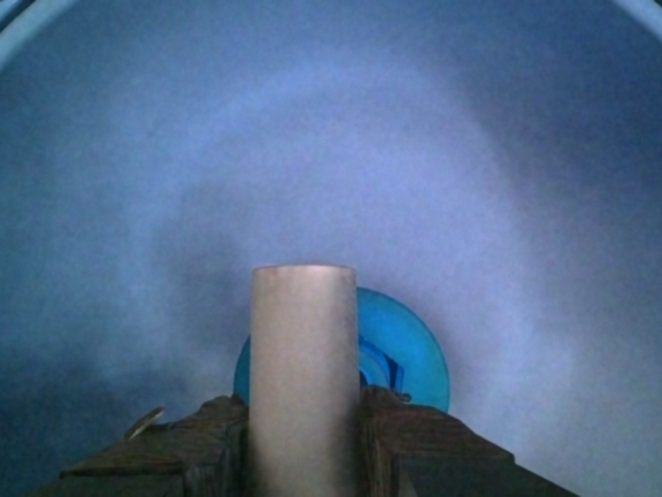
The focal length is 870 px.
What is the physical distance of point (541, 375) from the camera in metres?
0.16

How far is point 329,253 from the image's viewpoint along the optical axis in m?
0.16

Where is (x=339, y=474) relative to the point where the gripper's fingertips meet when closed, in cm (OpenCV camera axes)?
(0.4, 0.5, -1.3)

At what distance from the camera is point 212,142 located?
0.502ft

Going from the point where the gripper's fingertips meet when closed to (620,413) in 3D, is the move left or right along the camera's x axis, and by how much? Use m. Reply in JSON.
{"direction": "right", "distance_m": 0.052}

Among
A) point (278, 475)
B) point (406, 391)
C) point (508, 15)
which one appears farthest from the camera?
point (406, 391)

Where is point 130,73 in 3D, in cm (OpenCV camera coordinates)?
(-3.0, -2.7, 13.3)

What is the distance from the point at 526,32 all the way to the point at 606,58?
0.01 m

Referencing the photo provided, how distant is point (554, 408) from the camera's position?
15.5cm

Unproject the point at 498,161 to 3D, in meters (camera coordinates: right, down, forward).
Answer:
(0.029, -0.015, 0.152)

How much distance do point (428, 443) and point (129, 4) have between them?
2.67 inches

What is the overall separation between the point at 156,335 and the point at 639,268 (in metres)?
0.09

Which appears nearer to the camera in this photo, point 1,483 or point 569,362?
point 1,483

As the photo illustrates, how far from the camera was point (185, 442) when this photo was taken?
0.10 metres

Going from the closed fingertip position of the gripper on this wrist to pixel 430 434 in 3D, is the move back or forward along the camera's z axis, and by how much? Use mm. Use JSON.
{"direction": "back", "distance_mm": 25}

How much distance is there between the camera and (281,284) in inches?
4.26

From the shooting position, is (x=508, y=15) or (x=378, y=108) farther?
(x=378, y=108)

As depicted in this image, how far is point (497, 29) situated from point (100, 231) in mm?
73

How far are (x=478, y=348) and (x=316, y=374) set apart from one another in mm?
59

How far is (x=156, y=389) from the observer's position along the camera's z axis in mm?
159

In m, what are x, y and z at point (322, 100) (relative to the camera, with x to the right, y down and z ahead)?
(-0.001, -0.026, 0.152)

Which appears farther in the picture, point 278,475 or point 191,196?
point 191,196

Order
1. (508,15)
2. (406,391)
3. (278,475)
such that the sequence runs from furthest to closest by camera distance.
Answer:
(406,391) > (508,15) > (278,475)

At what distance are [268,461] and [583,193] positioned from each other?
73mm

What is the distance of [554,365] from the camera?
156 mm

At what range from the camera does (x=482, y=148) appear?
0.15m

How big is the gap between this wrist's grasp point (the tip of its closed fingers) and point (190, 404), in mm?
48
